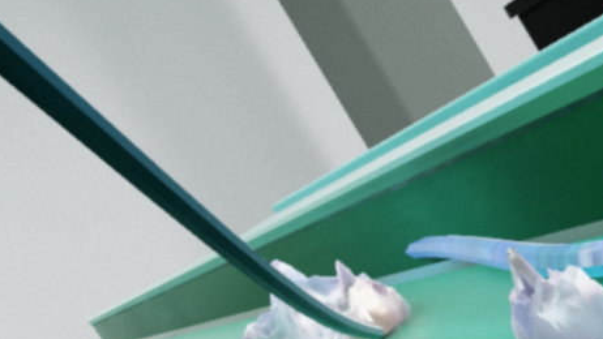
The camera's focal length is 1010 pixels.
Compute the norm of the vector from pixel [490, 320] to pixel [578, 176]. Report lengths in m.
0.099

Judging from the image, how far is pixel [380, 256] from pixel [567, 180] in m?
0.230

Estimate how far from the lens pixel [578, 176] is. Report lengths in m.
0.438

